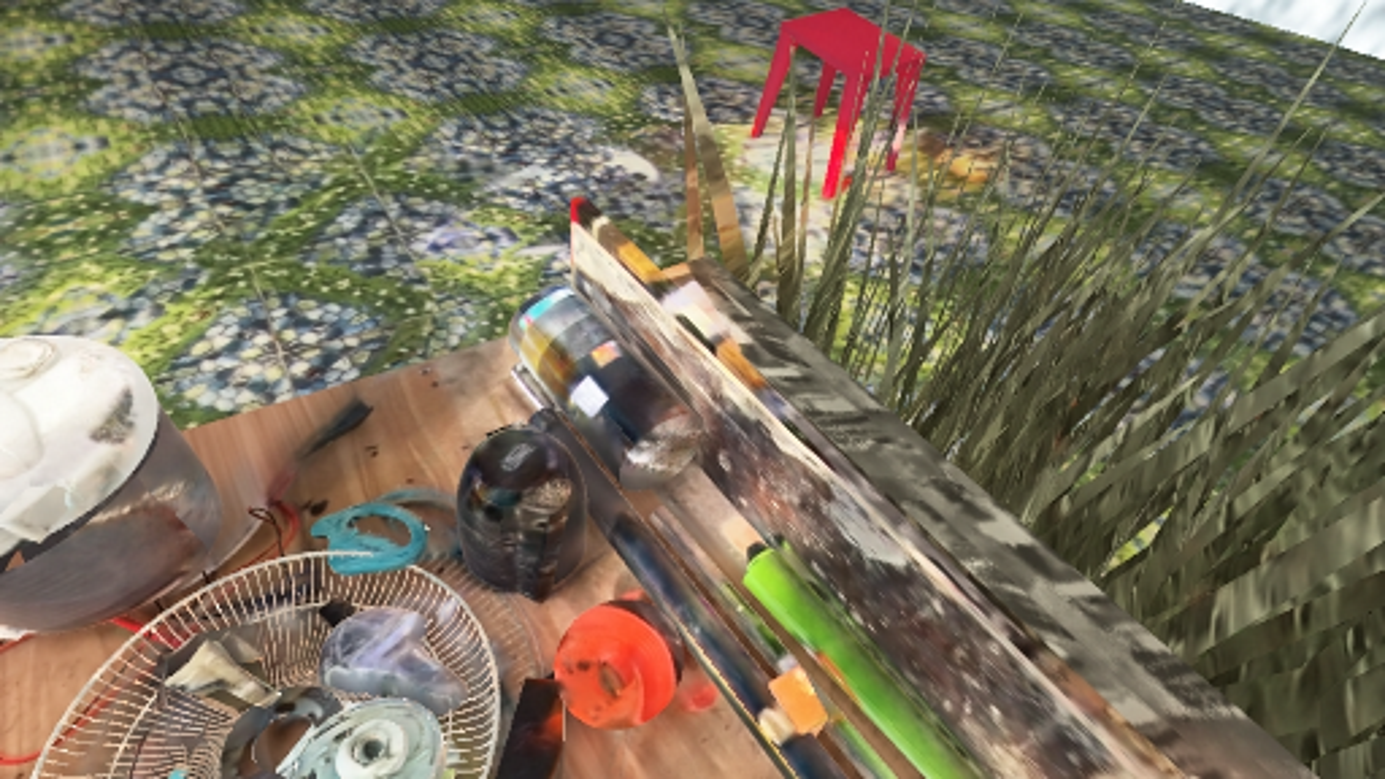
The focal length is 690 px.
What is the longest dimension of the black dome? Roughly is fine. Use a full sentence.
The maximum extent of the black dome is roughly 18cm.
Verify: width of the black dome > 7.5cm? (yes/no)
Yes
